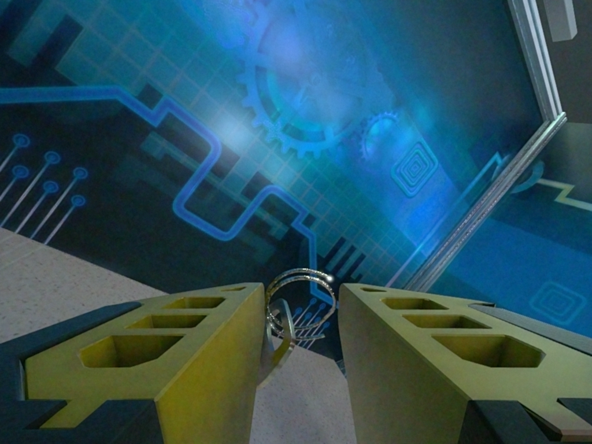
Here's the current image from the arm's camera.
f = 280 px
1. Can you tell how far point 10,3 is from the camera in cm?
33.4 centimetres
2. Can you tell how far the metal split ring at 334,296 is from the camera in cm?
8.1 centimetres
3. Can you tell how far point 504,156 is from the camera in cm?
80.2 centimetres
